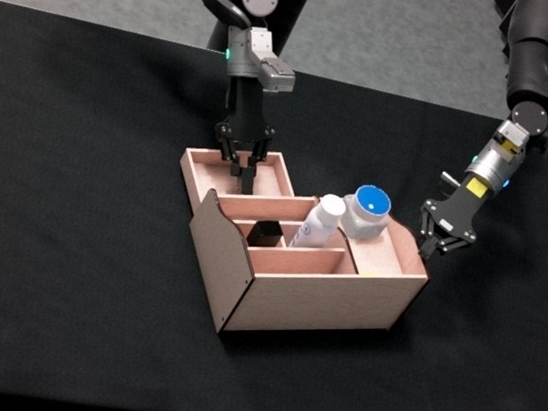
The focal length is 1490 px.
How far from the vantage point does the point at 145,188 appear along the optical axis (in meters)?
2.198

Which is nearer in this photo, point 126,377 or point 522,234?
point 126,377

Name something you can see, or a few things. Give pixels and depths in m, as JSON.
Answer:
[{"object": "square jar", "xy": [367, 229], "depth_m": 2.156}, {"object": "white bottle", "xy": [316, 235], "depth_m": 2.067}]

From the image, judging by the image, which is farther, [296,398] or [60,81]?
[60,81]

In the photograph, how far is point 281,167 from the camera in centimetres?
227.6

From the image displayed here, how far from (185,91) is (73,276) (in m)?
0.431

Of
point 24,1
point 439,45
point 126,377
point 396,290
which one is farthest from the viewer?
point 439,45

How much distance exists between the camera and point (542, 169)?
255.7 centimetres

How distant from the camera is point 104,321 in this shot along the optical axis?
6.651 feet

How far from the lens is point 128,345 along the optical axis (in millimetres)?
2018

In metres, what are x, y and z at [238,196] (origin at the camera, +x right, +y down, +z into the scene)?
(-0.051, -0.012, 2.131)

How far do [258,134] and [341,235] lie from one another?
214 millimetres

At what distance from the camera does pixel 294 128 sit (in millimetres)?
2392

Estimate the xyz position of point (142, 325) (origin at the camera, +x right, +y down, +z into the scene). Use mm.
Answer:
(-181, 165, 2047)

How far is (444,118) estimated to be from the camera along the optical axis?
254.3cm

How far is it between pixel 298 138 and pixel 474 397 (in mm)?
505

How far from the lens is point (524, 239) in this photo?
2.434 metres

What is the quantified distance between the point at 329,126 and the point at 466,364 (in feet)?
1.514
